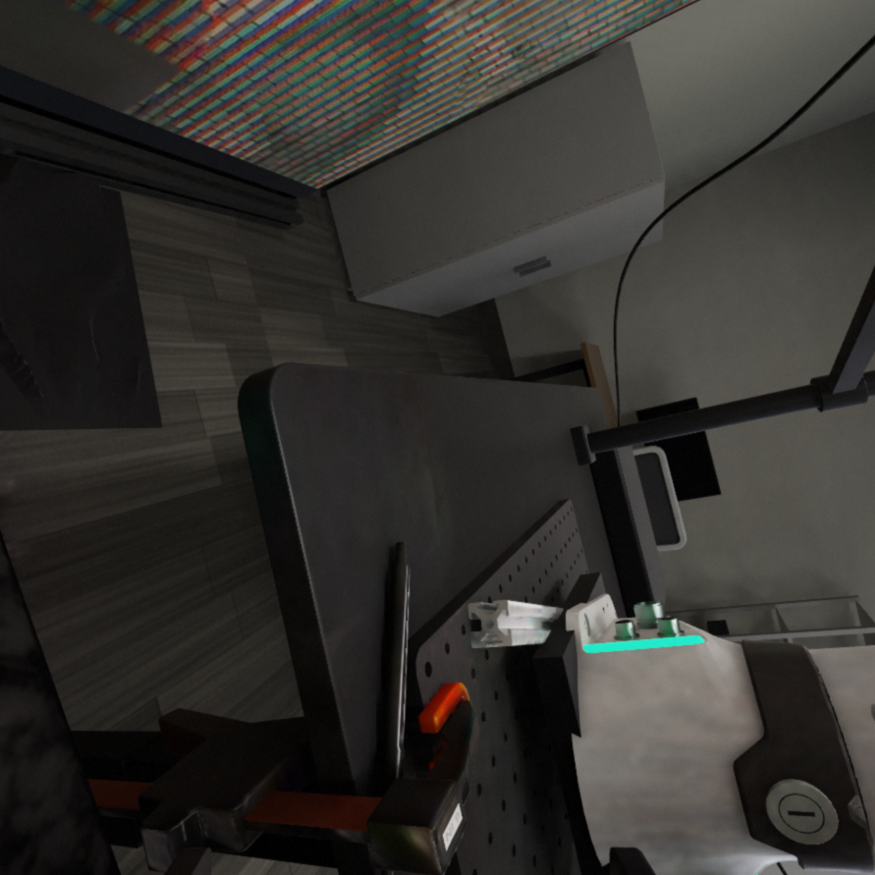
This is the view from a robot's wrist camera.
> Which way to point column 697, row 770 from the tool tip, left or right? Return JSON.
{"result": "right"}
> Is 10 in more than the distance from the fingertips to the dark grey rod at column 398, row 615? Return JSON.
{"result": true}
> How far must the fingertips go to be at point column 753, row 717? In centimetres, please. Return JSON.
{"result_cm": 26.9}
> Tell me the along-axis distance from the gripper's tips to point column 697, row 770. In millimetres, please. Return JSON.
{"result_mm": 186}
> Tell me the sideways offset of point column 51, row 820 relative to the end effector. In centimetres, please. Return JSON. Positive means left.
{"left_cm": 9.7}
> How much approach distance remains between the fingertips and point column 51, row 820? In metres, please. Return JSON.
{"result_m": 0.016}
